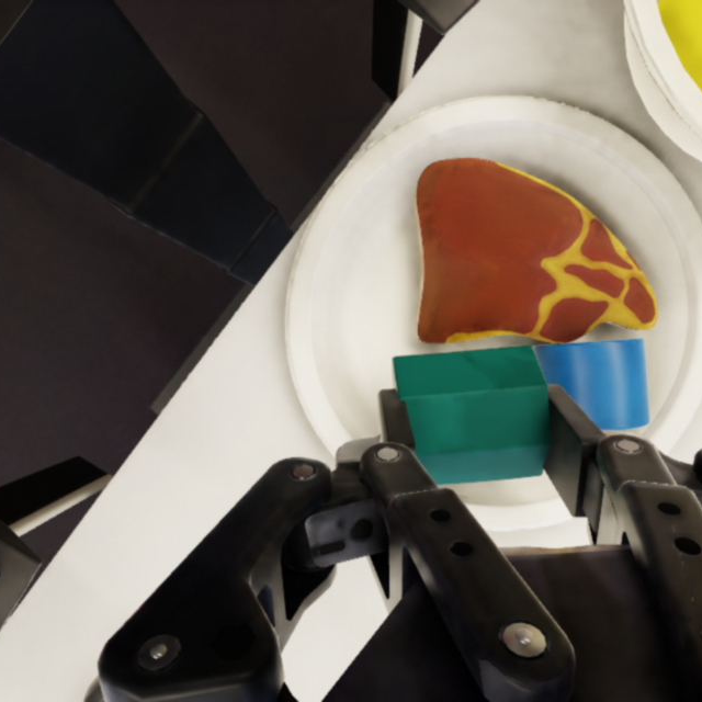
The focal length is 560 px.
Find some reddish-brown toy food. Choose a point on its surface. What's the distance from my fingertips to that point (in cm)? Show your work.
Where the fingertips would meet: pixel (465, 411), depth ≈ 17.0 cm
Reddish-brown toy food: pixel (498, 267), depth ≈ 19.4 cm
Ahead = object depth - fingertip depth = 19.4 - 17.0 = 2.4 cm
Right of the fingertips ≈ 1.6 cm
Down from the fingertips ≈ -4.7 cm
Distance = √(ahead² + right² + down²) = √(2.4² + 1.6² + (-4.7)²) = 5.5 cm
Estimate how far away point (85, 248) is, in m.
0.968
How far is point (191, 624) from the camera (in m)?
0.079
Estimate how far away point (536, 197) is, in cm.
19.0
